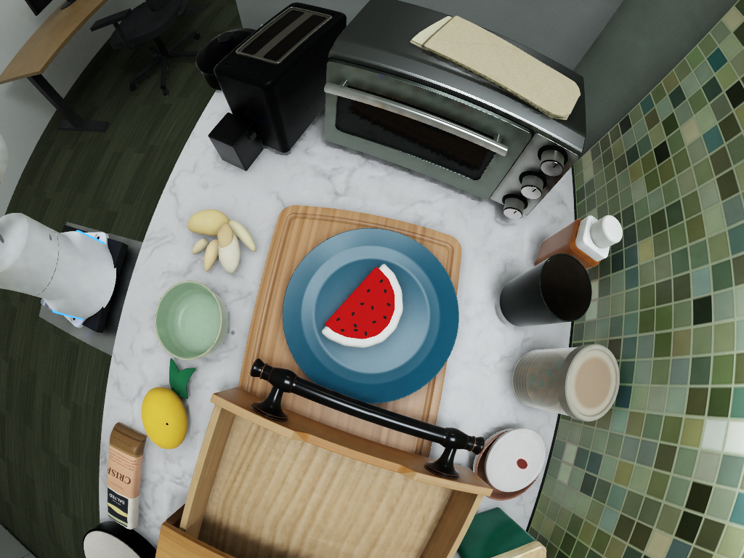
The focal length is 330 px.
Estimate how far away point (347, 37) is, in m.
0.382
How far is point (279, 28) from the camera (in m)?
0.398
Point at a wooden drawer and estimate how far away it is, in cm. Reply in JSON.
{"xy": [273, 466], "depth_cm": 40.6}
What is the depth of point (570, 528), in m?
0.331
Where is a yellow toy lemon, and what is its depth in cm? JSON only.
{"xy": [159, 410], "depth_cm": 38.0}
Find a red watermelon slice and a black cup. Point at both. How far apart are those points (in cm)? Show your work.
Red watermelon slice: at (349, 322), depth ~ 44.1 cm
Black cup: at (566, 296), depth ~ 44.2 cm
Gap across the image ~ 32.7 cm
Depth gap = 44.2 - 44.1 = 0.1 cm
Straight-line distance = sqrt(gap across the image**2 + depth gap**2) = sqrt(32.7**2 + 0.1**2) = 32.7 cm
